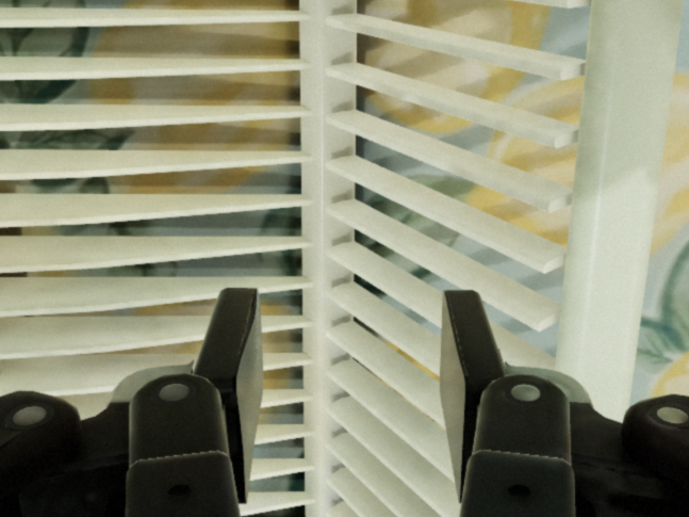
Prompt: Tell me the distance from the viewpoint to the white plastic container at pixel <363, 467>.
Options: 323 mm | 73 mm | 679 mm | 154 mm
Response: 323 mm

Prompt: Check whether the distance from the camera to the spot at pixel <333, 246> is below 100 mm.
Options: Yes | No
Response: No

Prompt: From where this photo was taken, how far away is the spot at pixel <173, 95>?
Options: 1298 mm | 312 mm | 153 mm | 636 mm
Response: 312 mm

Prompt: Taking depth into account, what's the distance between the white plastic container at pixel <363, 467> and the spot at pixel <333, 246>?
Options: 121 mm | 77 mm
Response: 77 mm

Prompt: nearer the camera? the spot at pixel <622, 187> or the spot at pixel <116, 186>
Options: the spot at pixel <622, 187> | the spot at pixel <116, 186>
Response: the spot at pixel <622, 187>

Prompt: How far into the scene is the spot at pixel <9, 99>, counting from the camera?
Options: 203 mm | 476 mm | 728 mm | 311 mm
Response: 311 mm

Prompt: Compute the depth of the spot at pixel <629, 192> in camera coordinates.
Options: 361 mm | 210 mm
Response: 210 mm

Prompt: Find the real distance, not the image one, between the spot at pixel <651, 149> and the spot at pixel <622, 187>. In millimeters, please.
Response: 10 mm

